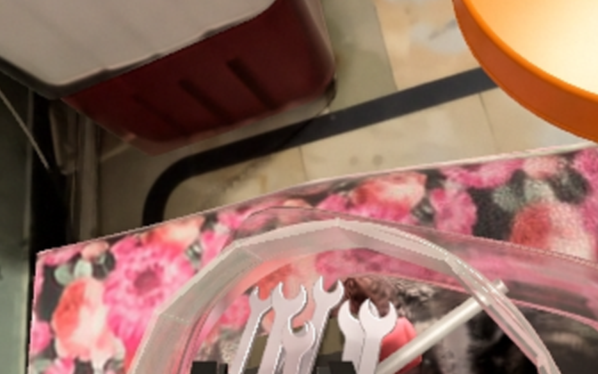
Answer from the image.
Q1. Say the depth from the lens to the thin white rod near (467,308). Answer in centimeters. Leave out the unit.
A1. 21.3

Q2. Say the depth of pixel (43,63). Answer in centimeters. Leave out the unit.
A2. 85.1

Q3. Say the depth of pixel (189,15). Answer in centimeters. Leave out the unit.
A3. 81.4

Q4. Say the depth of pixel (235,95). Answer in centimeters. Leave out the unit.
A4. 102.9

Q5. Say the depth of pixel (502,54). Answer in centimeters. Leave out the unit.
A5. 15.7

